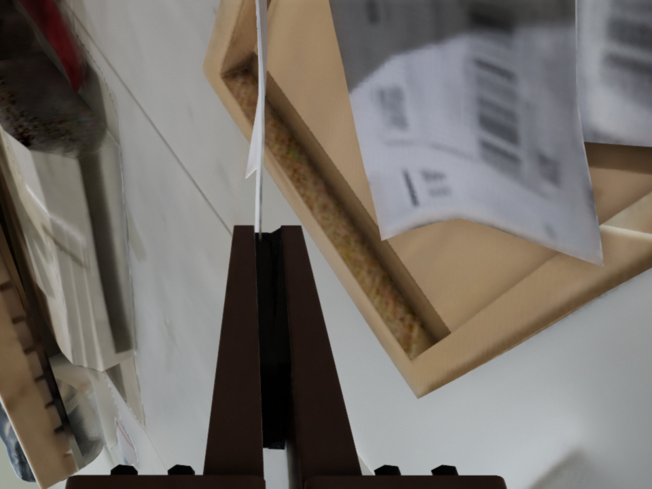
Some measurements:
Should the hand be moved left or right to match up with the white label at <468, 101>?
That's right.

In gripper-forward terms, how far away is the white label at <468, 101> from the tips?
Looks like 4.6 centimetres.

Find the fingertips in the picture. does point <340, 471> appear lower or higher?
Point <340, 471> is lower in the picture.

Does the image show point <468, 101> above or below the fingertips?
In the image, point <468, 101> is above the fingertips.

